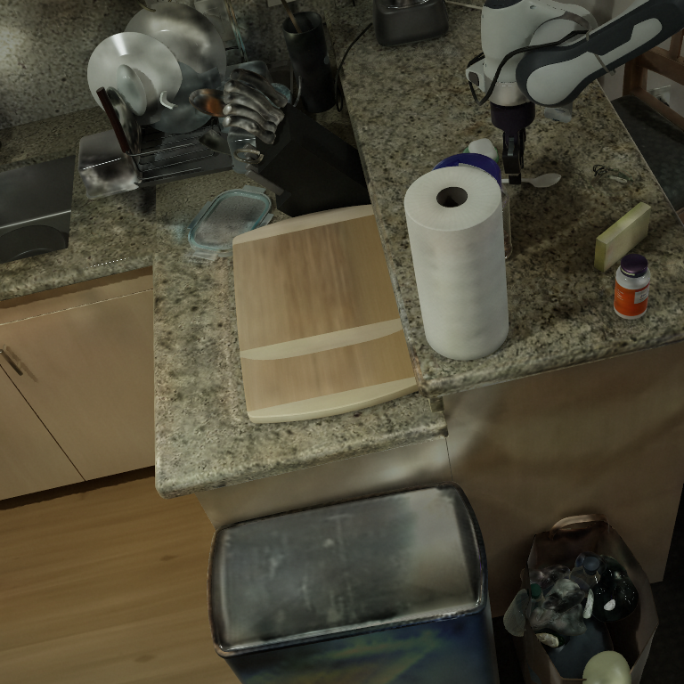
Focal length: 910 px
Depth reading at the surface at [315, 572]?
(A) 2.3 metres (B) 0.8 metres (C) 1.1 metres (D) 1.6 metres
(D)
Does the white paper towel roll seen at [466, 227] appear closer to the camera than the crumpled translucent wrappers seen at [542, 617] in this picture?
(A) No (B) Yes
(B)
Depth of the pale yellow sponge seen at [635, 232] from the viewer?
(A) 2.8 metres (B) 0.8 metres (C) 1.5 metres
(C)
Tell me which of the surface at [394, 542] and the surface at [112, 308] sits nearer to the lens.
(A) the surface at [112, 308] (B) the surface at [394, 542]
(B)
i need the depth for the surface at [329, 63]
(A) 2.1 metres (B) 9.7 metres (C) 4.5 metres (D) 21.0 metres
(A)
Please give distance of the white paper towel roll seen at [466, 227] from the crumpled translucent wrappers seen at [542, 617].
(A) 0.9 metres (B) 1.5 metres (C) 2.6 metres (D) 0.6 metres
(A)
What depth would a depth sensor at the camera report for the surface at [73, 352]?
(A) 2.1 metres (B) 3.1 metres (C) 1.5 metres
(A)
